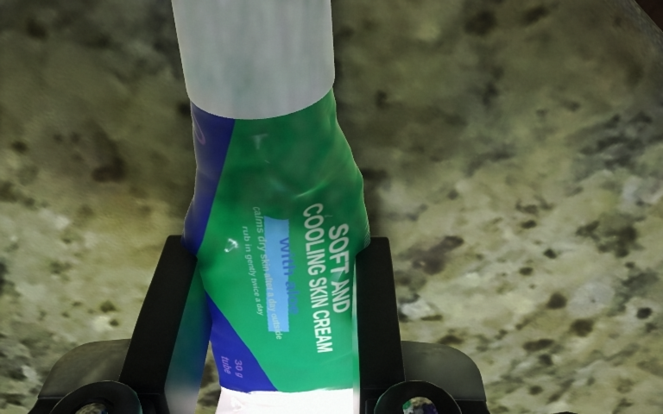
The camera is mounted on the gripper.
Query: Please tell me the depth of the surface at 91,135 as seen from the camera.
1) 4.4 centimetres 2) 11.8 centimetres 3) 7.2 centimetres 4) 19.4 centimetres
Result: 2) 11.8 centimetres
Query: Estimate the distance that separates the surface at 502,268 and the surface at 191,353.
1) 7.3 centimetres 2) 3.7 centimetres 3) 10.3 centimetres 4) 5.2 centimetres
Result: 1) 7.3 centimetres
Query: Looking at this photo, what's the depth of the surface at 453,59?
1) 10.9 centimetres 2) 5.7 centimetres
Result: 1) 10.9 centimetres
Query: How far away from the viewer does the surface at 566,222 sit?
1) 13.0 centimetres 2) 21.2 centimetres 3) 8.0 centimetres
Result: 1) 13.0 centimetres
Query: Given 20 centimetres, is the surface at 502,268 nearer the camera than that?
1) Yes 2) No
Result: 1) Yes
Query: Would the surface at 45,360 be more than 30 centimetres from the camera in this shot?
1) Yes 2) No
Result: 2) No
